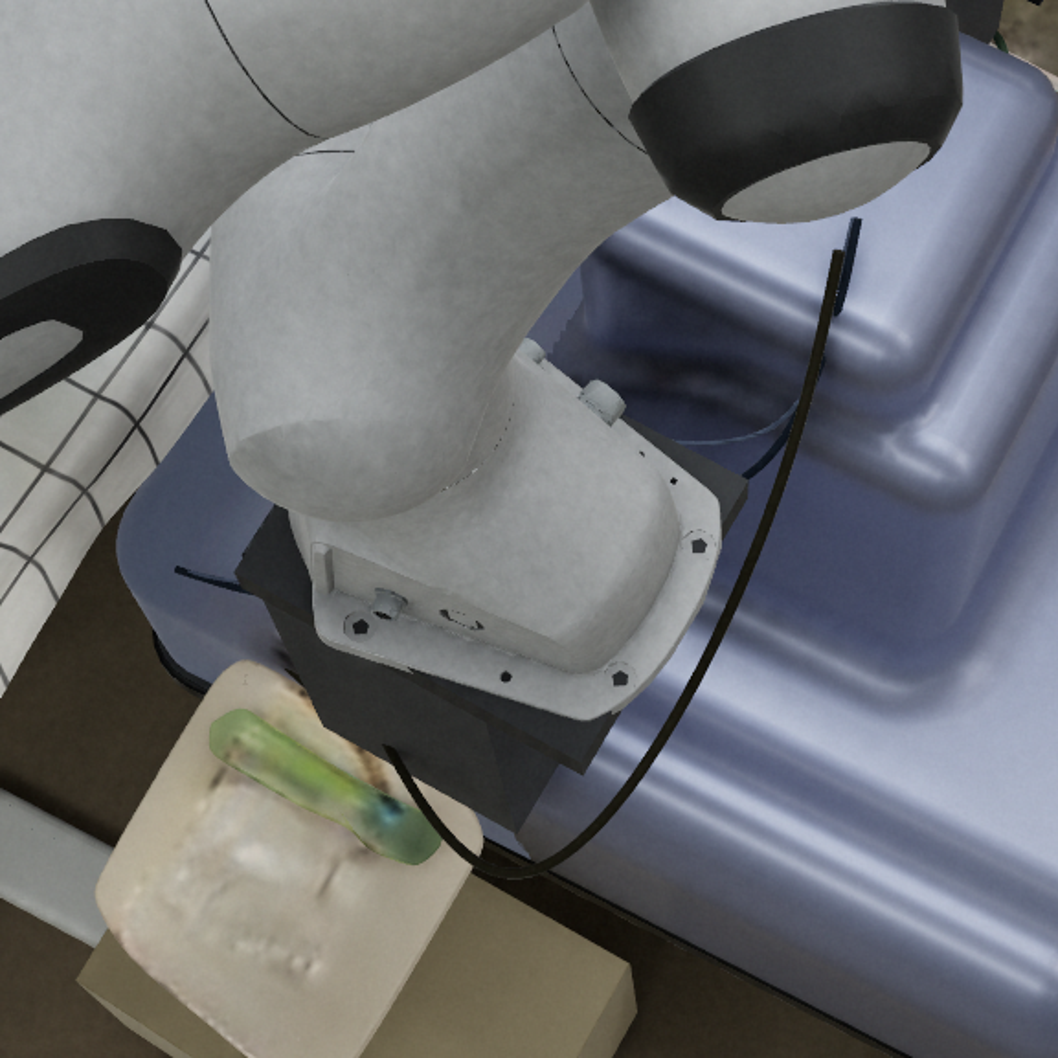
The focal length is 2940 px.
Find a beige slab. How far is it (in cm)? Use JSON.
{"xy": [206, 891], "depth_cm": 186.0}
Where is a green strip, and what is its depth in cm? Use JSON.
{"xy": [267, 766], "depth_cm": 187.6}
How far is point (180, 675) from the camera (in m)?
2.070
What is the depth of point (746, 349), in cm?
157.1
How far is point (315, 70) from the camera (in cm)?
83.0
